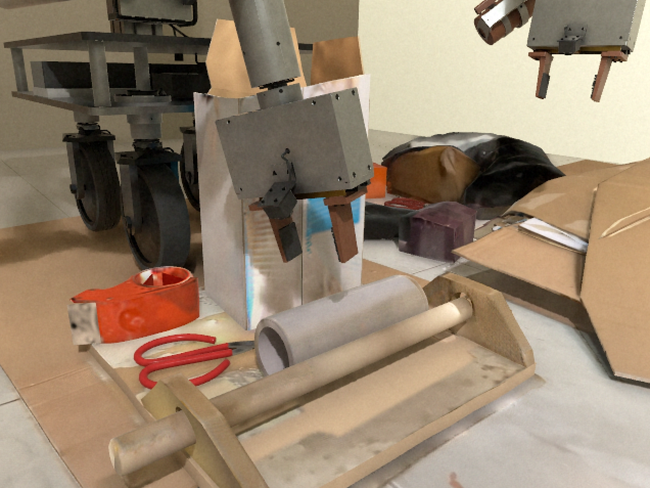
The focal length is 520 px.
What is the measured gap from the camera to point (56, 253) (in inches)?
39.67

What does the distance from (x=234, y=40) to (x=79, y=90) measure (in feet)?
1.09

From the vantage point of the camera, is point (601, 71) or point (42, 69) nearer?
point (601, 71)

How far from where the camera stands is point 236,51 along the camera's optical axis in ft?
2.37

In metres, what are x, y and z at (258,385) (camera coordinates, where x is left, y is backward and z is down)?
(0.061, -0.477, 0.128)

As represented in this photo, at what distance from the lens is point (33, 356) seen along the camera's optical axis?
2.131ft

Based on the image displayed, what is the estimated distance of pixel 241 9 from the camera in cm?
45.4

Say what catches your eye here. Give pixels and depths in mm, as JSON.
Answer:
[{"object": "dark purple box", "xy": [444, 228], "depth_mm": 987}, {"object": "brown rod", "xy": [269, 393], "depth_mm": 475}, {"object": "orange curved casing", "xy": [121, 313], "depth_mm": 641}, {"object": "red handled scissors", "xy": [175, 360], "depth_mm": 599}]

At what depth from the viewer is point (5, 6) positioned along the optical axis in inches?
19.16

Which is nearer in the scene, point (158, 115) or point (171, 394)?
point (171, 394)

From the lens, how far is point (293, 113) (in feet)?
1.53

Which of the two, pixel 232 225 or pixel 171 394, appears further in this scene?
pixel 232 225

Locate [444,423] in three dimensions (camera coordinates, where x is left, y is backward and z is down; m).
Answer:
(-0.120, -0.529, 0.180)

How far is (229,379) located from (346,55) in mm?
451

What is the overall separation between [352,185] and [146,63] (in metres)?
0.56

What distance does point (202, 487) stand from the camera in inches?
17.56

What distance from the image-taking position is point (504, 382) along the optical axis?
58.5cm

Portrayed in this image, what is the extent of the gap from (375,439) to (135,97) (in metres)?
0.58
